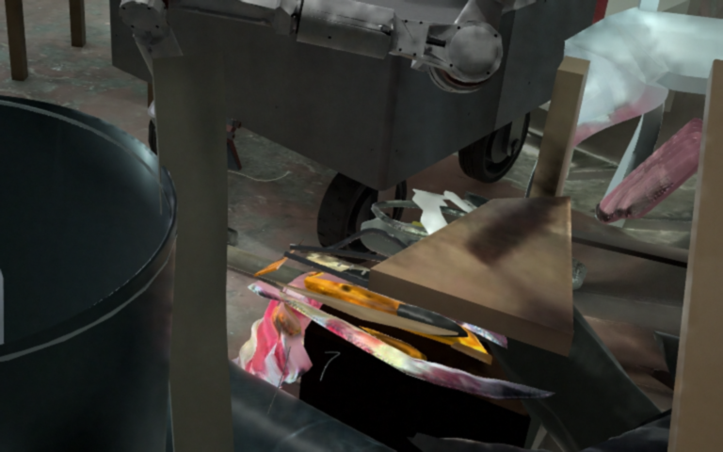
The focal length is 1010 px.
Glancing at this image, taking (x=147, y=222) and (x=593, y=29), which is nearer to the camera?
(x=147, y=222)

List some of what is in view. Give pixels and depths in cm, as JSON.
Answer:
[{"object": "crumpled pink sheet", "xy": [275, 346], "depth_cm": 112.8}]

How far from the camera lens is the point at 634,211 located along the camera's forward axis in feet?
4.181

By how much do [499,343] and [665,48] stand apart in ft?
1.739

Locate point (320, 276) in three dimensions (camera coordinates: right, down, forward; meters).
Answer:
(-0.047, 0.057, 1.143)

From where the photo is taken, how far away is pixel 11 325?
1082mm

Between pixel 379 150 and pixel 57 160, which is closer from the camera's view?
pixel 57 160

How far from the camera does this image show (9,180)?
0.997 m

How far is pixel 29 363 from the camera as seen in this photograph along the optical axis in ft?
2.189

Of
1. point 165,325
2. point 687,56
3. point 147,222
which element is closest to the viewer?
point 165,325

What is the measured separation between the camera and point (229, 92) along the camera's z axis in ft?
4.778

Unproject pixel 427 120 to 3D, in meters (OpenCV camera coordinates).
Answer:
(0.090, -0.143, 1.358)

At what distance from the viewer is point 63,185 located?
3.238ft

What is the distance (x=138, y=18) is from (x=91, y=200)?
19.6 centimetres

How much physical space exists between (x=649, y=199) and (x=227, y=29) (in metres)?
0.618

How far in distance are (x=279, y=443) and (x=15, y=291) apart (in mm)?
324

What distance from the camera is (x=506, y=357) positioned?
1.140 metres

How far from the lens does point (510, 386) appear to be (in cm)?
99.3
